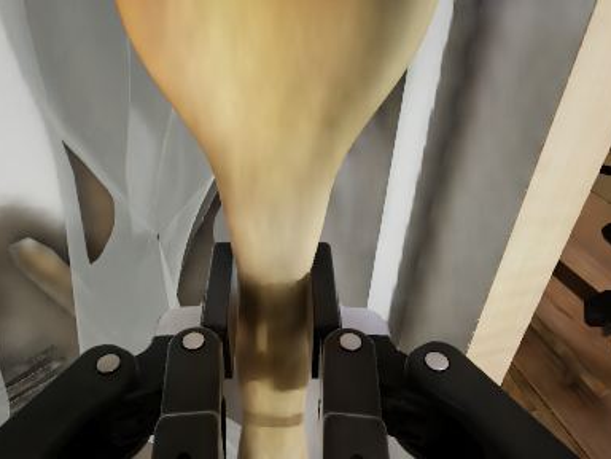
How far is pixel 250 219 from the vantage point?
12.0 centimetres

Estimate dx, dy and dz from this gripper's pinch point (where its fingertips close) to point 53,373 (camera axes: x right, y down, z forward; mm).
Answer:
(-104, 54, 52)

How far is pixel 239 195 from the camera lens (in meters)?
0.117

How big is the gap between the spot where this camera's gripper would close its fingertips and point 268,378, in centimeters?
3.8

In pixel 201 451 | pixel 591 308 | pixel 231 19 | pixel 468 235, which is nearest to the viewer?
pixel 201 451

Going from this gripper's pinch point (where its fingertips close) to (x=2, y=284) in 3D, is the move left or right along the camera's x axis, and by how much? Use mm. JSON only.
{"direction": "left", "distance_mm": 105}

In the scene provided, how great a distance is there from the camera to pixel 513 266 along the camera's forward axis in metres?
0.118

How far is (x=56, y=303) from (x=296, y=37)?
0.480 feet

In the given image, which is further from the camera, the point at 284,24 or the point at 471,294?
the point at 471,294

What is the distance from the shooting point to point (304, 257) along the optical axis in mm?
128

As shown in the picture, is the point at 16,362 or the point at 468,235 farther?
the point at 16,362

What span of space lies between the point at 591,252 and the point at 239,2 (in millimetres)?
806

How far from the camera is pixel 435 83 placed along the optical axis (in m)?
0.118

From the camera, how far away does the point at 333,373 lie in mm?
100

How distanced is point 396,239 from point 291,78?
0.061 m

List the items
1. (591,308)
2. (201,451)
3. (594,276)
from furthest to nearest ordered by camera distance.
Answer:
(594,276) > (591,308) > (201,451)

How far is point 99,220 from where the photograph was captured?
15.5cm

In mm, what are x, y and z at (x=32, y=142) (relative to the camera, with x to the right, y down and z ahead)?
(-89, -28, 146)

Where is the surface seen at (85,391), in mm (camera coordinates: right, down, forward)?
(-46, 33, 93)

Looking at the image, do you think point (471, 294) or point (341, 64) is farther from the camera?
point (471, 294)

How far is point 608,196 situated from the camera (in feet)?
2.973

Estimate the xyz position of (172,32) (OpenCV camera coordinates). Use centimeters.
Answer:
(-2.9, -4.2, 9.8)

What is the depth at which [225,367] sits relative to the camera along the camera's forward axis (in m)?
0.122

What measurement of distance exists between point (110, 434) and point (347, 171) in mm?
105

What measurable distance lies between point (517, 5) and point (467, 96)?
0.079 ft

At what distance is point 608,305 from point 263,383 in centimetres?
40.7

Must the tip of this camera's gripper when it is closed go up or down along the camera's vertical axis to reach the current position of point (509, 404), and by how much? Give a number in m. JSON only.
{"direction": "down", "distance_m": 0.023}
